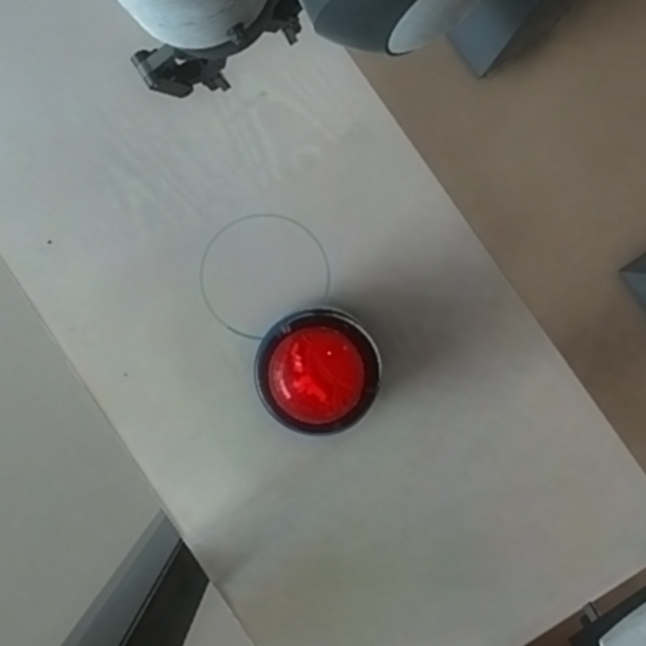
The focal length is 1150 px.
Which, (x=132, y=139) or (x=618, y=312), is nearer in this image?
(x=132, y=139)

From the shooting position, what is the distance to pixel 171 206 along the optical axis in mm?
1072

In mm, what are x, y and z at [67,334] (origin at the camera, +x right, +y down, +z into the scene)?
(-242, 11, 1082)

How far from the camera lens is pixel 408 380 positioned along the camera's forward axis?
3.534 ft

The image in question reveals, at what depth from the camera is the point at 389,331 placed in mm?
1074

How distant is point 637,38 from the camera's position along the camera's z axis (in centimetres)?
177.6

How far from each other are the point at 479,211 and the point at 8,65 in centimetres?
91.6

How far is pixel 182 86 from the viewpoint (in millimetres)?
753

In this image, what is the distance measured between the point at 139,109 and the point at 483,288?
36.2 cm

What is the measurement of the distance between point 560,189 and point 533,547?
2.747ft

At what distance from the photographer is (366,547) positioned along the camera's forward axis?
1088 mm

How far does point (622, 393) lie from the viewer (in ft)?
5.948

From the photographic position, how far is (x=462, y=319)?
1.072 metres

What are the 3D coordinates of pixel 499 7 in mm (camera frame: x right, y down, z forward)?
(212, -378, 1366)

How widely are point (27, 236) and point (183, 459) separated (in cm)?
25.8

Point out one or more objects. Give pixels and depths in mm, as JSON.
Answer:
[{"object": "button", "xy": [320, 346], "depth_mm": 958}]

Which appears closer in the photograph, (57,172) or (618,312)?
(57,172)
